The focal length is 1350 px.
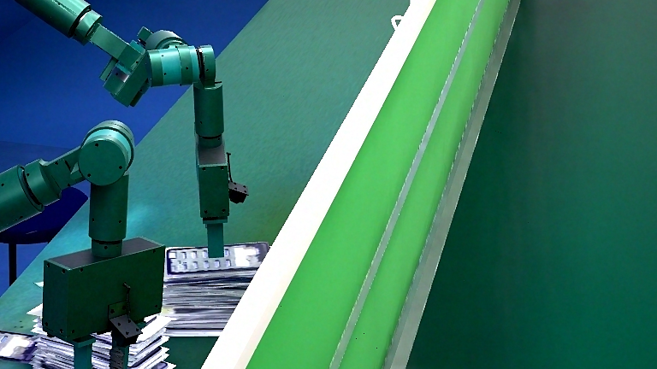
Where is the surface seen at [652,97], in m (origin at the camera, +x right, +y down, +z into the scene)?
(0.769, -0.206, 3.200)

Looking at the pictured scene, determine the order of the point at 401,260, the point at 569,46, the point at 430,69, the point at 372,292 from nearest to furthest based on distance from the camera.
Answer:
the point at 372,292 → the point at 401,260 → the point at 430,69 → the point at 569,46

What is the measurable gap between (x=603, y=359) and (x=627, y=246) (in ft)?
1.357

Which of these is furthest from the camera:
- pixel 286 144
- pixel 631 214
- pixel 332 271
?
pixel 286 144

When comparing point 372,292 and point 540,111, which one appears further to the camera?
point 540,111

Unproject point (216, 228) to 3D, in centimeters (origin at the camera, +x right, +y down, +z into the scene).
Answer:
(-17.2, 6.7, 206.0)

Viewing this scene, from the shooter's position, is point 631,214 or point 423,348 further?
point 631,214

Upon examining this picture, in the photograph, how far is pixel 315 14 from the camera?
12.247ft

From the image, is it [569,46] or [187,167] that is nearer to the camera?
[187,167]

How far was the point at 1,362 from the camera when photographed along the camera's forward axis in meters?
2.061

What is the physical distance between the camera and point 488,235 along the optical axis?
250.5cm

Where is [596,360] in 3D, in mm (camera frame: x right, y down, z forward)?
(420, 277, 2111)

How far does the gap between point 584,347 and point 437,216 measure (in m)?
0.452

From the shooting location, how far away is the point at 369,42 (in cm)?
352.6

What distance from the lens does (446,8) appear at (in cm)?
242.3

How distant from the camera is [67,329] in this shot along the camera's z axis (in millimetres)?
1534

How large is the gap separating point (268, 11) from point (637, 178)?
53.32 inches

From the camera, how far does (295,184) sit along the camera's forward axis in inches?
106.03

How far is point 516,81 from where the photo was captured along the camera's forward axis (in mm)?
3279

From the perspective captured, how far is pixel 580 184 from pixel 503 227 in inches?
10.91

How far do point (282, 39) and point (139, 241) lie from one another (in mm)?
1950

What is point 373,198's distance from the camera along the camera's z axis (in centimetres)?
180.4

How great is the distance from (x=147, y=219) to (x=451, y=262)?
0.578 m
